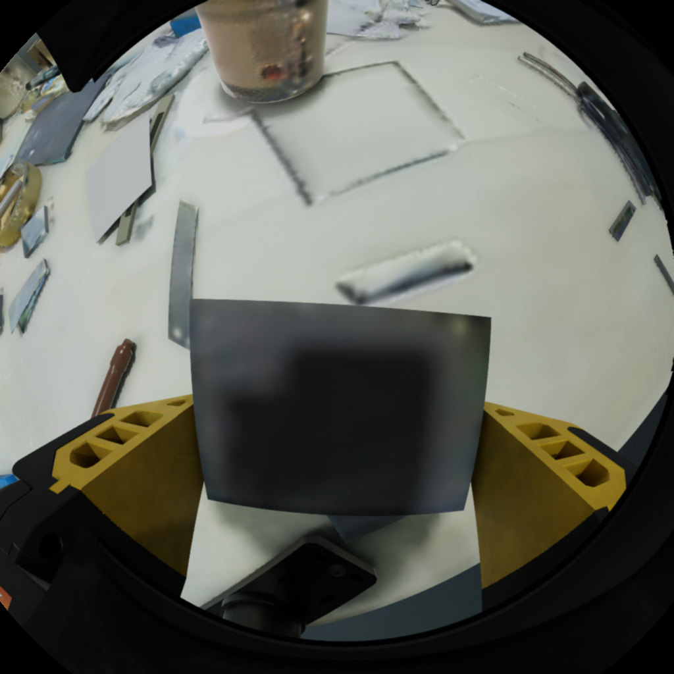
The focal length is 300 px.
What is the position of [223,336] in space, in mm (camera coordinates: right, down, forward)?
(-33, 0, 82)

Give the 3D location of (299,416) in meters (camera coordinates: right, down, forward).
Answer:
(-0.011, 0.023, 0.083)

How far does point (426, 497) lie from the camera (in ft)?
0.276

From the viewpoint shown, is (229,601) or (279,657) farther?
(229,601)

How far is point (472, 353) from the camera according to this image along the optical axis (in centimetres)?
8.0

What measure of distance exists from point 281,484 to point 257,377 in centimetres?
3.6

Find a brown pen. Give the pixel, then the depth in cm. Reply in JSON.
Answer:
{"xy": [105, 391], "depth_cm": 15.2}

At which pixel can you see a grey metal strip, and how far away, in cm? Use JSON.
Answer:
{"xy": [185, 235], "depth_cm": 16.3}

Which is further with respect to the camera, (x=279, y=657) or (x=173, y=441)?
(x=173, y=441)

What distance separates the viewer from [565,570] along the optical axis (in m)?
0.008

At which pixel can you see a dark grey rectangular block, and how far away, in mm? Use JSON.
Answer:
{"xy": [309, 430], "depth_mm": 83}

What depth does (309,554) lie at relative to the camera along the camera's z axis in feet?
0.526

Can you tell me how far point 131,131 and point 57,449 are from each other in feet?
0.785

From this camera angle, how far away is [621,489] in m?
0.034

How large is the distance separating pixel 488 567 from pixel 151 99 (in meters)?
0.347

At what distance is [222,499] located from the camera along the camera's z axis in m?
0.086

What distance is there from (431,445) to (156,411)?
8.4 centimetres

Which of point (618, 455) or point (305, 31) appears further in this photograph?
point (305, 31)

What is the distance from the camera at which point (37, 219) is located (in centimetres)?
14.9

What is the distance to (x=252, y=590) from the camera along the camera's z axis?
0.520 feet
